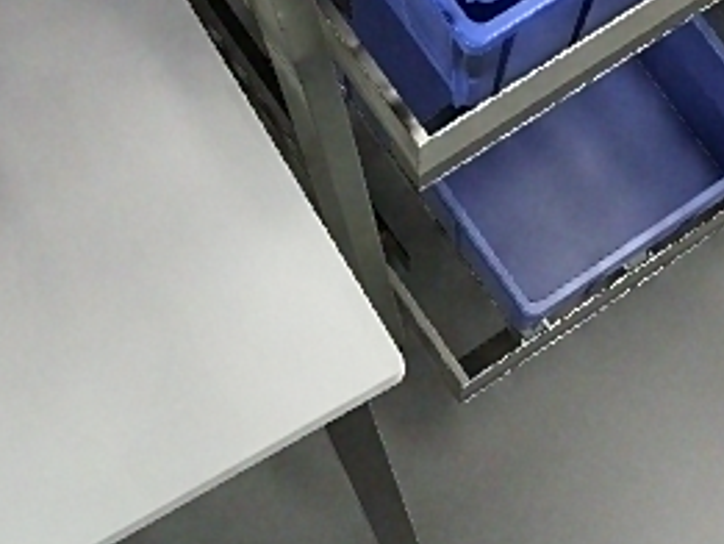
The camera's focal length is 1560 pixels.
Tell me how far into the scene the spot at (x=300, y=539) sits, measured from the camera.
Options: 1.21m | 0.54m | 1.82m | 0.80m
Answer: 1.82m
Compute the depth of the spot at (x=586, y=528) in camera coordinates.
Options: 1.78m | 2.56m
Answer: 1.78m
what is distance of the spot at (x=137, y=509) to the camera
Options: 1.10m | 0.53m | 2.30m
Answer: 1.10m
